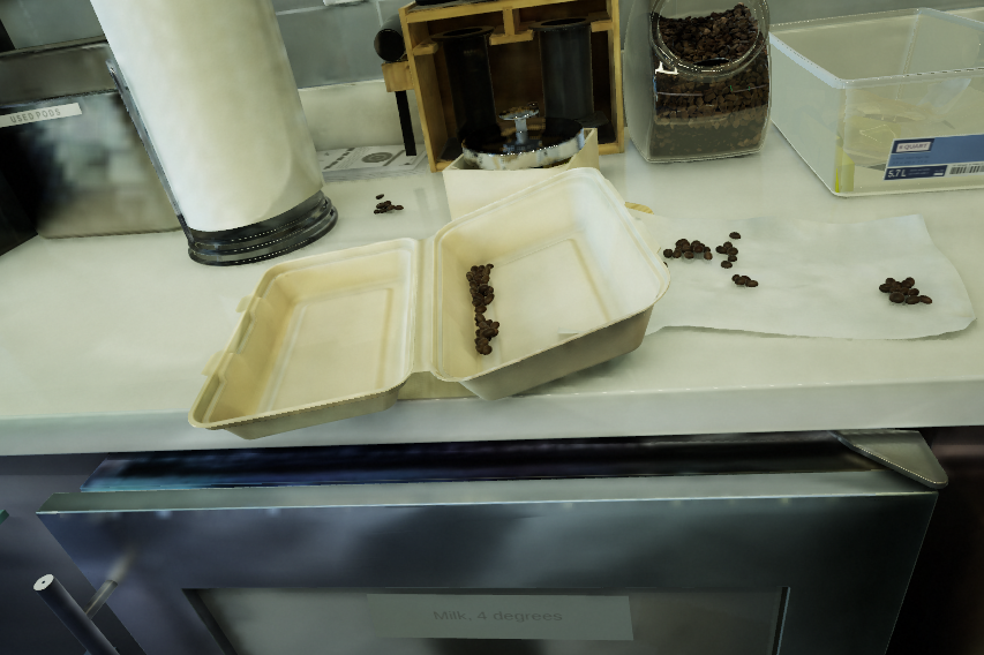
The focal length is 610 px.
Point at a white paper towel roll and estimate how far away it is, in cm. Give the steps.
Pixel: (200, 47)
Edges: (123, 76), (280, 30)
Size in pixels = √((280 − 123)² + (76 − 30)²) = 164 px
Physical size ≈ 14.6 cm
Depth = focal length × physical size ÷ size in pixels = 610 × 14.6 ÷ 164 = 54.3 cm
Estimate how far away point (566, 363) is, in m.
0.377
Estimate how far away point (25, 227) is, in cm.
78.6
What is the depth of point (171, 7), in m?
0.518
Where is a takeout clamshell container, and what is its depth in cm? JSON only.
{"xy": [298, 360], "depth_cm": 46.1}
